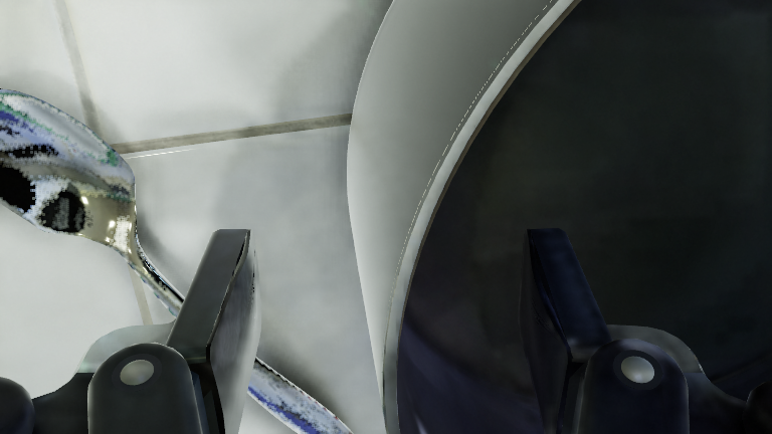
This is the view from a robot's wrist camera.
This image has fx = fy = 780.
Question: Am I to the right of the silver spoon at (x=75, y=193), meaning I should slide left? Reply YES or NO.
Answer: YES

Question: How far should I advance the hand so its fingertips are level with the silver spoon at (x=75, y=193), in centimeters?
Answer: 5 cm

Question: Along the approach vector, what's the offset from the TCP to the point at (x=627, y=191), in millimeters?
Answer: 73 mm

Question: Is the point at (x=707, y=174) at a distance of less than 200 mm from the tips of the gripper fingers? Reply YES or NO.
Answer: YES

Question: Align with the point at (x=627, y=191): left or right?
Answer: Right

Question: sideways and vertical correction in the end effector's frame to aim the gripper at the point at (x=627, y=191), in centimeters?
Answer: 7 cm to the right, 2 cm down

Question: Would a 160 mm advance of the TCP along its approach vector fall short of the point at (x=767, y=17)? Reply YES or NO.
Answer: NO

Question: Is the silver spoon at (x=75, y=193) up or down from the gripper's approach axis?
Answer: Down

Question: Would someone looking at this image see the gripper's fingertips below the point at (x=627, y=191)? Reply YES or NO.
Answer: YES

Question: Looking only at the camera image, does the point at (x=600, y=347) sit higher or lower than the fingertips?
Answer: Lower

